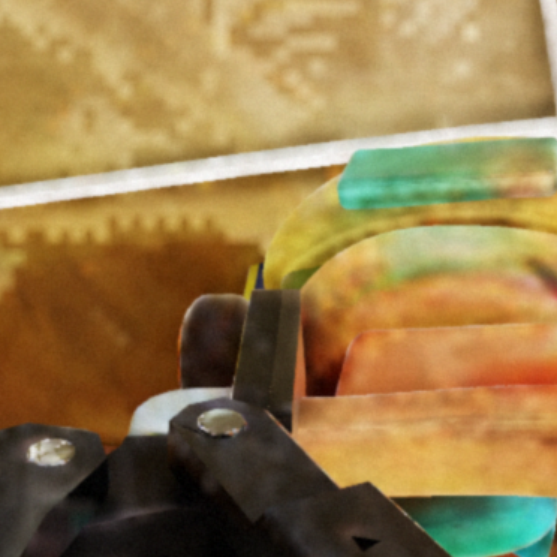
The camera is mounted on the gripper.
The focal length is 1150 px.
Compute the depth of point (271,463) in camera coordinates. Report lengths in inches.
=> Roughly 4.5 in from the viewpoint.
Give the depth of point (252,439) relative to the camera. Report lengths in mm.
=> Estimated at 118 mm.
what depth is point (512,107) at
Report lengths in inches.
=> Roughly 13.2 in from the viewpoint.
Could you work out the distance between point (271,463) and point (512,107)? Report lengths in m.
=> Approximately 0.241 m.
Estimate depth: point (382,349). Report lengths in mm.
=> It's roughly 151 mm from the lens.
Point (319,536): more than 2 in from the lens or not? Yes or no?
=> Yes
